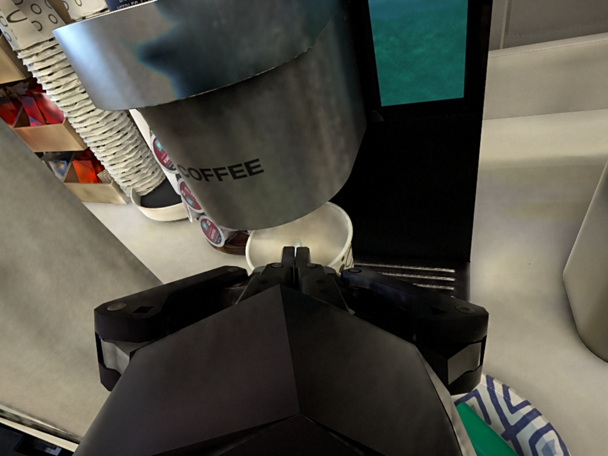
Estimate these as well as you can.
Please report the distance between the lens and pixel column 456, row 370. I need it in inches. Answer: Maybe 4.1in.
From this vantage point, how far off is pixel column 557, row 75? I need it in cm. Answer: The depth is 50.5cm.
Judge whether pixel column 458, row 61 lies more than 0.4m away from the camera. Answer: nope
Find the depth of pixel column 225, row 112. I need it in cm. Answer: It's 16.5cm away.
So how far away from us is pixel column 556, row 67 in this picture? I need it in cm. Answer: Estimated at 49.9cm.
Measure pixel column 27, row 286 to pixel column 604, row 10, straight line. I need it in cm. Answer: My estimate is 69.4cm.
